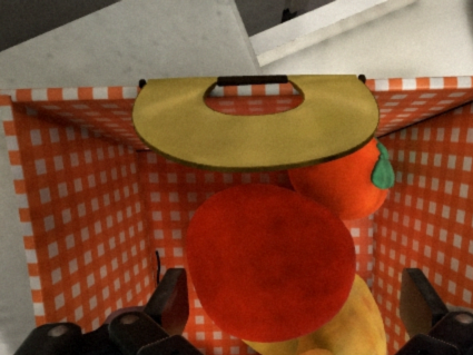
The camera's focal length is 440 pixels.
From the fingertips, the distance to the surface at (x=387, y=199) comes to 3 inches.
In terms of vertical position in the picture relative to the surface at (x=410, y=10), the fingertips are further down.
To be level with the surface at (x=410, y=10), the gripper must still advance 10 inches.
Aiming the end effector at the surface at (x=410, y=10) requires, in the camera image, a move up.
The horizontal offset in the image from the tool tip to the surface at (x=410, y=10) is 4 inches right.
